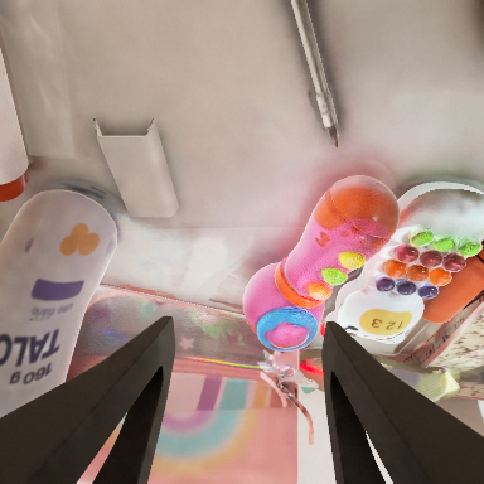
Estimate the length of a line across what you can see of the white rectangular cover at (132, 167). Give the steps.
Actual size ≈ 3.4 cm
Endpoints: (112, 173), (165, 158)
Size in the image = √((165 - 112)² + (173 - 158)²) = 55 px
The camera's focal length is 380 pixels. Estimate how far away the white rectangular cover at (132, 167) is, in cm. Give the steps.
Depth = focal length · actual size / size in the image = 380 · 3.4 / 55 = 23.5 cm
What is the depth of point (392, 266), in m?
0.25
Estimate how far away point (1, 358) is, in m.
0.17
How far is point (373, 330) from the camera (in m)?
0.29
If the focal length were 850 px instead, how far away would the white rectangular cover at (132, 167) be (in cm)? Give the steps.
Depth = focal length · actual size / size in the image = 850 · 3.4 / 55 = 52.5 cm
